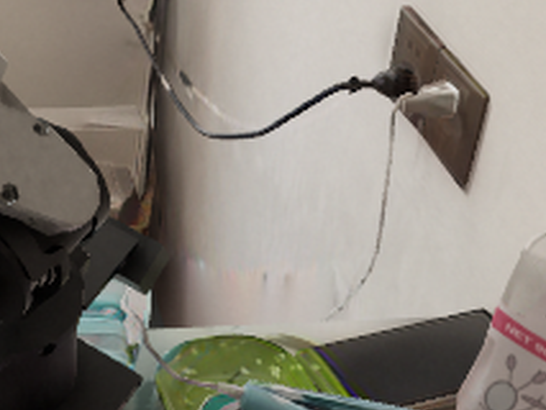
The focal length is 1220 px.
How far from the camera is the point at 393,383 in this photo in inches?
33.48

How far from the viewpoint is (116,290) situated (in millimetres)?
758

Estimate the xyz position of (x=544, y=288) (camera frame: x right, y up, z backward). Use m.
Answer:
(0.161, -0.049, -0.766)

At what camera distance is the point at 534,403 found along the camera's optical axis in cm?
79.0

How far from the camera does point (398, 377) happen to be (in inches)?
33.70

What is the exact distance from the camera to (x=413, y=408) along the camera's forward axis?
837mm

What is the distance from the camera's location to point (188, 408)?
809 mm

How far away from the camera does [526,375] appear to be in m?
0.786

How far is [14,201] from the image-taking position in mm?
430

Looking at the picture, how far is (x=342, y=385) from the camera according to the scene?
33.07 inches
